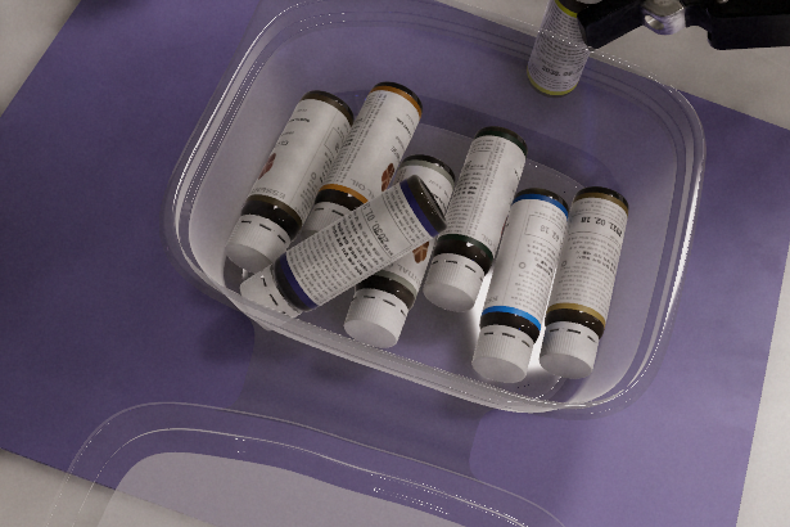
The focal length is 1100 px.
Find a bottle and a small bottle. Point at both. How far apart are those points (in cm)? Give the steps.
Bottle: pixel (361, 176), depth ≈ 43.1 cm
Small bottle: pixel (478, 194), depth ≈ 43.7 cm
Offset across the image ≈ 4.6 cm
Depth offset = 43.7 - 43.1 = 0.6 cm
Straight-line distance = √(offset across the image² + depth offset²) = √(4.6² + 0.6²) = 4.6 cm
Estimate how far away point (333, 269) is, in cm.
39.8
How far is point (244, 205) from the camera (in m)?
0.42
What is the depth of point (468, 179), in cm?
44.2
